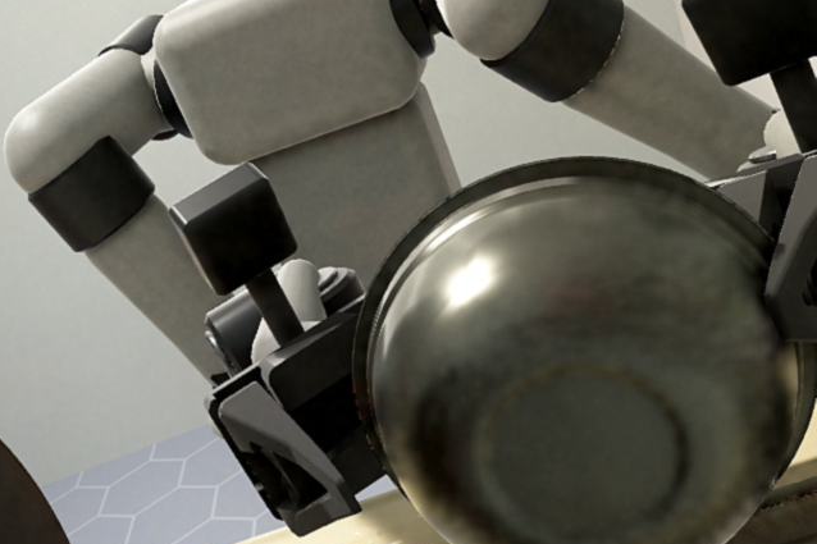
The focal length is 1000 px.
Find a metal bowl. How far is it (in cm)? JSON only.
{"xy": [567, 420], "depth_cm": 29.1}
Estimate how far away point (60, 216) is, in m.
0.796
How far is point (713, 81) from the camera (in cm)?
72.2
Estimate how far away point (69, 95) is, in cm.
79.7
